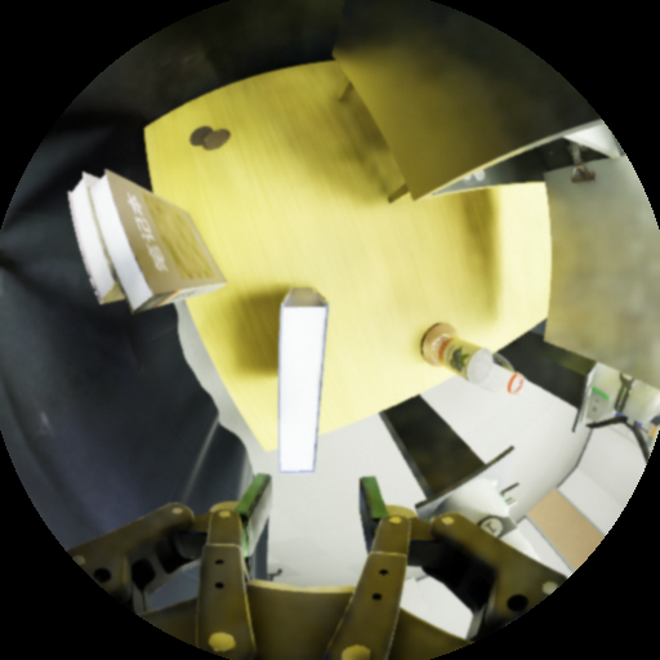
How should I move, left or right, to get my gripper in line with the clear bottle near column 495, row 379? Looks like right.
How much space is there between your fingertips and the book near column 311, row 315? approx 4.8 inches
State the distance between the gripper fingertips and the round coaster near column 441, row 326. Roughly 16.7 inches.
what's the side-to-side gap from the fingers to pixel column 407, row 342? Should be 6.5 inches to the right.
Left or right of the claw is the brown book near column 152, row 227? My answer: left.
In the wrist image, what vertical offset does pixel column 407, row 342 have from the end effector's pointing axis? 4.0 inches up.
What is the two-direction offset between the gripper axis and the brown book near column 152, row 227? Go 7.4 inches to the left and 8.3 inches up.
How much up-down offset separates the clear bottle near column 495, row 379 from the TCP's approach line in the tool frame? Move 1.4 inches up.
